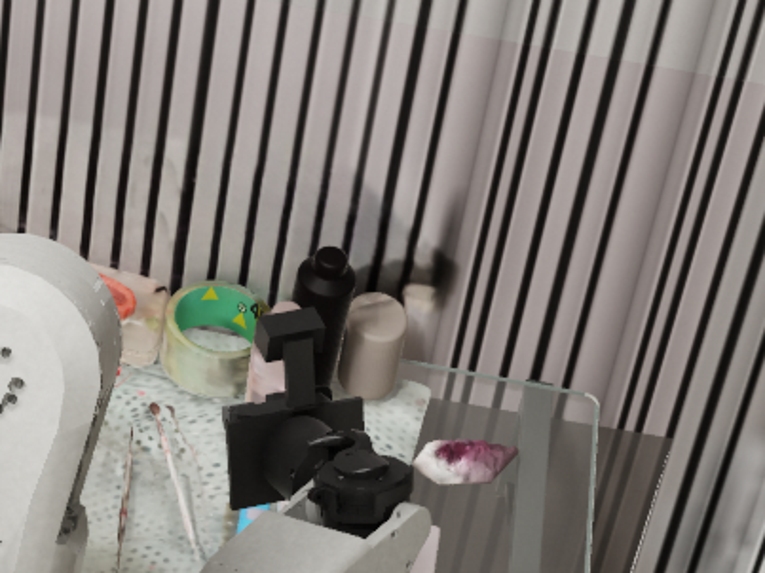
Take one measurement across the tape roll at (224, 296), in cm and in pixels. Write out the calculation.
Real span ≈ 10.0 cm
Edges: (193, 392), (227, 281)
Span in the image = √((227 - 193)² + (392 - 281)²) = 116 px
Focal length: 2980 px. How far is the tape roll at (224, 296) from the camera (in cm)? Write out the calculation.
Depth = focal length × real span / span in the image = 2980 × 10.0 / 116 = 256.9 cm
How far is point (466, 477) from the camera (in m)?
2.39
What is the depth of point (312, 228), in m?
2.42
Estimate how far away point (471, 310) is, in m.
2.46
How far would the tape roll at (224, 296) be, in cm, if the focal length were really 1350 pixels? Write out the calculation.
Depth = focal length × real span / span in the image = 1350 × 10.0 / 116 = 116.4 cm
